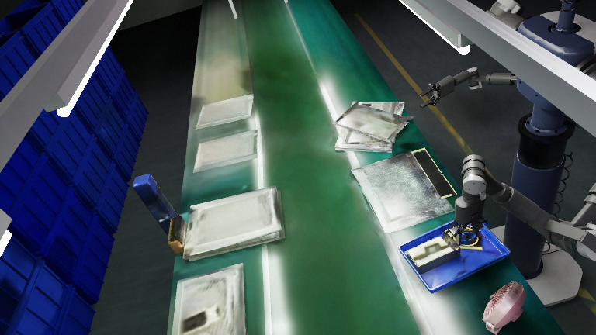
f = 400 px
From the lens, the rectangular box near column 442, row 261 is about one hundred thirty-eight centimetres away.
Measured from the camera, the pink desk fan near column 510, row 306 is one hundred ten centimetres away.
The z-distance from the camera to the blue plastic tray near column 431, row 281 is one hundred thirty-six centimetres.
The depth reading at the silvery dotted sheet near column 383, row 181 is one hundred seventy-eight centimetres.
